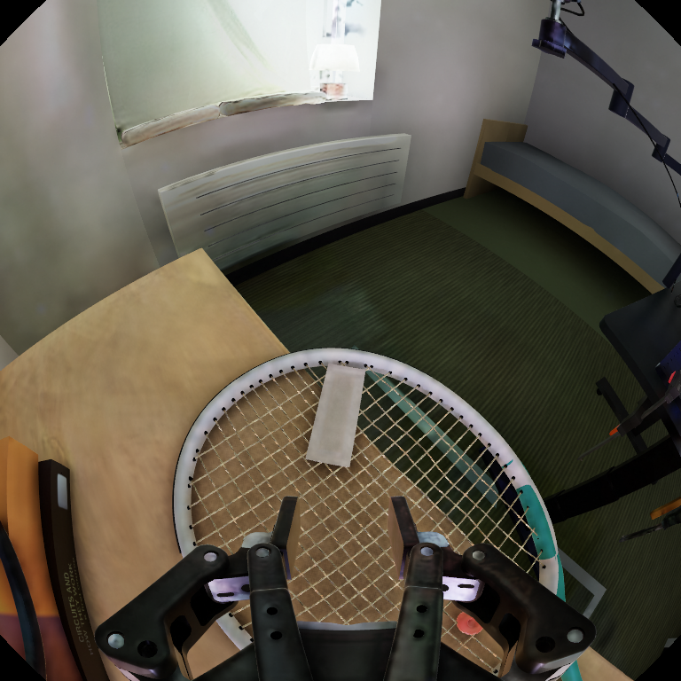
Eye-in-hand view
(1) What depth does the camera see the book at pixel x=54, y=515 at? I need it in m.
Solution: Roughly 0.157 metres.
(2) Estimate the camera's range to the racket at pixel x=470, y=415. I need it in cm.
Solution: Roughly 25.4 centimetres.
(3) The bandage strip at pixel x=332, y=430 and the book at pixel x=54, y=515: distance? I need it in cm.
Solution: Roughly 27.3 centimetres.
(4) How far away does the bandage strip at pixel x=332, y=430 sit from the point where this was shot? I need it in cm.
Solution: Roughly 25.0 centimetres.
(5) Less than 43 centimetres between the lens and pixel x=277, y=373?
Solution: Yes.
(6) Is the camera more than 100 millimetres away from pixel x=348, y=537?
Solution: Yes.
